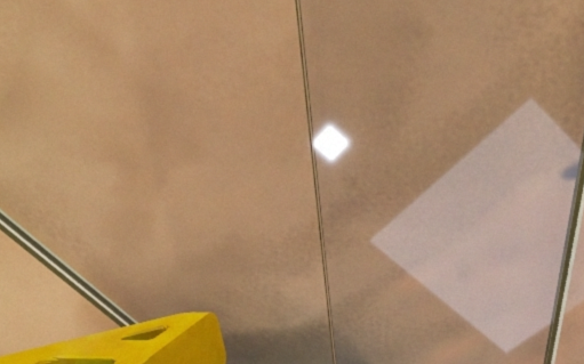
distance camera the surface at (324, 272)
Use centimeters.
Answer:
10.9 centimeters
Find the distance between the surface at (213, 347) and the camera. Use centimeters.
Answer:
9.8 centimeters
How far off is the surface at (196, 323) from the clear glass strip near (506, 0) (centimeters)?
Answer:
7.6 centimeters
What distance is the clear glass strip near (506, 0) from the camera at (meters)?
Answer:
0.078 meters
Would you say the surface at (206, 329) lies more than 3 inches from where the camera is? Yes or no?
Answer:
yes
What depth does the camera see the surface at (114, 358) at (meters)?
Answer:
0.079 meters
